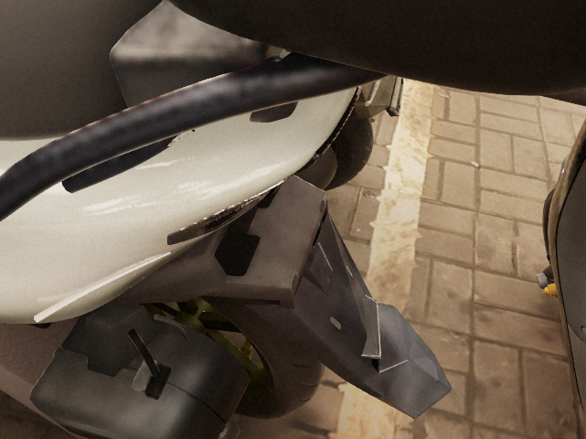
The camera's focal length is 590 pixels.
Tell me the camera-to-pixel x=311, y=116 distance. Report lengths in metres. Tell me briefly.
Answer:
The distance between the lens and pixel x=311, y=116 is 0.428 m.
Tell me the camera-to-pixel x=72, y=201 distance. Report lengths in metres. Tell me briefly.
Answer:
The distance between the lens and pixel x=72, y=201 is 0.421 m.
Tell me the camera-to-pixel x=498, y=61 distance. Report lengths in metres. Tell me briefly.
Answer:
The distance between the lens and pixel x=498, y=61 is 0.251 m.
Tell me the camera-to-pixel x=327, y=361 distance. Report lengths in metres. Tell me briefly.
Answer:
The distance between the lens and pixel x=327, y=361 is 0.687 m.
